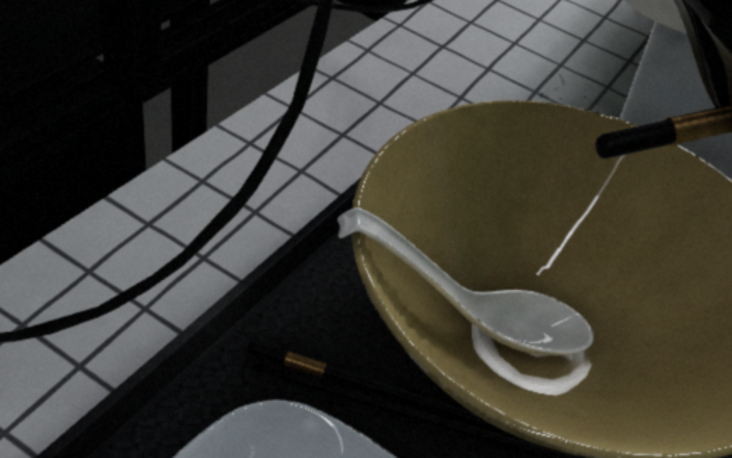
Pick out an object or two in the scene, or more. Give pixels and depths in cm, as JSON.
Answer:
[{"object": "black chopsticks", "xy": [557, 457], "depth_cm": 38.2}, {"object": "chopstick", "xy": [426, 402], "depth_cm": 39.0}, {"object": "white spoon", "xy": [547, 321], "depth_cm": 43.1}]

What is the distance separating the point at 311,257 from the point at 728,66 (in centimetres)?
28.6

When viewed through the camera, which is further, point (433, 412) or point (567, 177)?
point (567, 177)

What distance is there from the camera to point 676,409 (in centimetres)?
37.6

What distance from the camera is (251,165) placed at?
50.2 centimetres

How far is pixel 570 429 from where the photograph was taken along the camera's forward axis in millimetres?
369

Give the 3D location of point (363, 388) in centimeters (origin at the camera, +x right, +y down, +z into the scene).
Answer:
(-0.2, 7.9, 39.2)

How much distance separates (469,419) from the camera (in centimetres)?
38.9

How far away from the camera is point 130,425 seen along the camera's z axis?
36.0cm

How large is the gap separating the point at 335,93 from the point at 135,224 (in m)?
0.182

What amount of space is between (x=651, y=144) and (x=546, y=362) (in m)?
0.217

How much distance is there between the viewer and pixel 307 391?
390 millimetres

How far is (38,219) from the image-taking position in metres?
0.849

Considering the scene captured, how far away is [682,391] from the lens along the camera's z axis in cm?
38.8

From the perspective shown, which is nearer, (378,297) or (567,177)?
(378,297)

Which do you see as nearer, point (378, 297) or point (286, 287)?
point (378, 297)

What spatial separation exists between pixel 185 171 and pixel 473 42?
10.49 inches

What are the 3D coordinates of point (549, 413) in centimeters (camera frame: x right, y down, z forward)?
(8.7, 8.9, 38.5)
